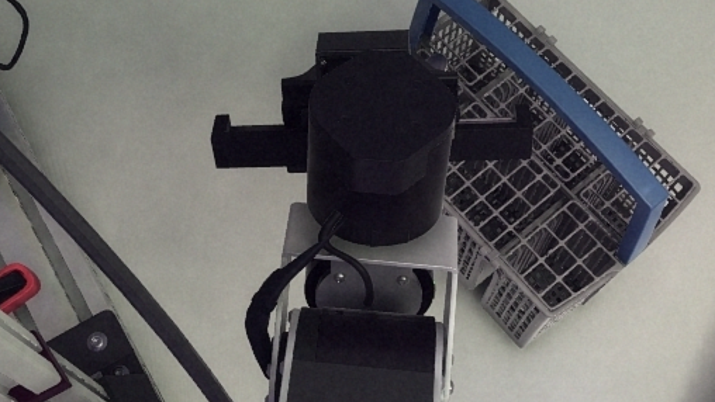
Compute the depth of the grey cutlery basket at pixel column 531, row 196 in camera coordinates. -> 75.5 centimetres
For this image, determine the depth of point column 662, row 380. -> 77.6 centimetres
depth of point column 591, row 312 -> 79.5 centimetres
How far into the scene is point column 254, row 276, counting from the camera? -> 80.3 centimetres
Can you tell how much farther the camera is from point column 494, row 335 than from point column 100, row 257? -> 59.0 centimetres
